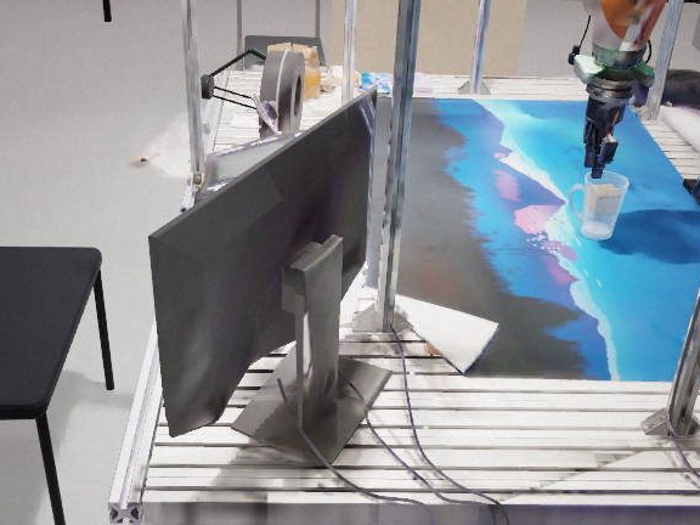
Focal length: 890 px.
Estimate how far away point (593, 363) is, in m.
1.56
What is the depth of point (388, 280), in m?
1.58
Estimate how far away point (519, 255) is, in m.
1.87
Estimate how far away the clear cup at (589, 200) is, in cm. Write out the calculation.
True span: about 11.2 cm
Edges: (568, 193), (619, 211)
Apparent span = sqrt((619 - 568)^2 + (211 - 193)^2) = 54 px
Distance from the camera = focal length * true span / apparent span = 890 * 11.2 / 54 = 184.6 cm
